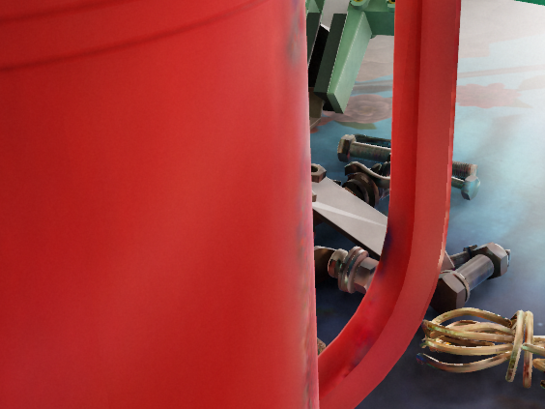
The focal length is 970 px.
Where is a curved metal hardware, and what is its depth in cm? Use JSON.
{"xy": [352, 167], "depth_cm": 42.7}
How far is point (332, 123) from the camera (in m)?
0.524
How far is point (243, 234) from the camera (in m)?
0.164
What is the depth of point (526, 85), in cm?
55.3
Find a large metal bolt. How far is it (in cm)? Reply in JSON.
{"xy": [345, 148], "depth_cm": 47.0}
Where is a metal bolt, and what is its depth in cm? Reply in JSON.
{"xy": [473, 185], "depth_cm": 42.9}
